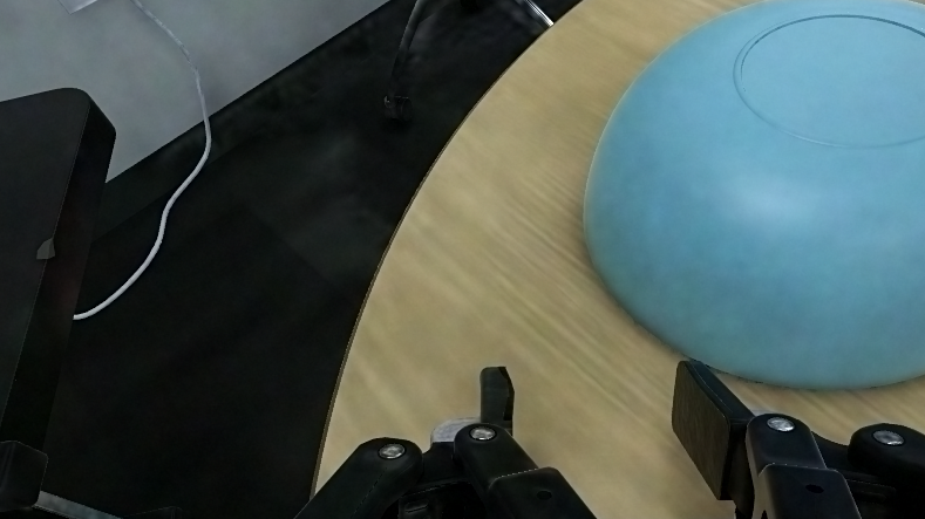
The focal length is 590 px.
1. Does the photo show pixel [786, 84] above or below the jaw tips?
In the photo, pixel [786, 84] is above the jaw tips.
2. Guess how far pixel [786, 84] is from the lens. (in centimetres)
It's 19.8 centimeters away.
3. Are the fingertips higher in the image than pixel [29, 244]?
No.
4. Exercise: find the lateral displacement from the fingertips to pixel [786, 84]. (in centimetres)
Roughly 7.2 centimeters to the right.
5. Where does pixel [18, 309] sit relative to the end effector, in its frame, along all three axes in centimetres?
18.9 centimeters to the left, 1.2 centimeters up and 3.8 centimeters forward.
